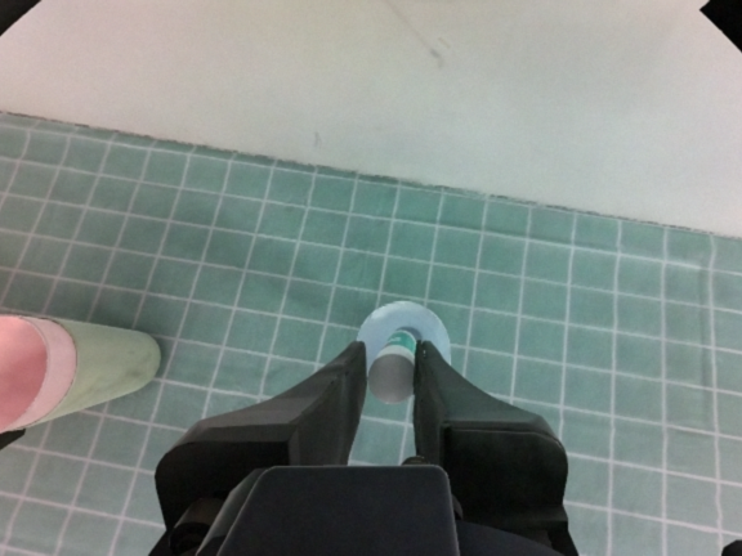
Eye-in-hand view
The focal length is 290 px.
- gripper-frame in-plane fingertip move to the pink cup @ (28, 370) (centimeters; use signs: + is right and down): (-29.4, 6.4)
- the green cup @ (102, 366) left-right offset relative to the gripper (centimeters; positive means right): -22.7
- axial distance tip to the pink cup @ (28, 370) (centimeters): 9.7
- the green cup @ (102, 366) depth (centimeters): 22.2
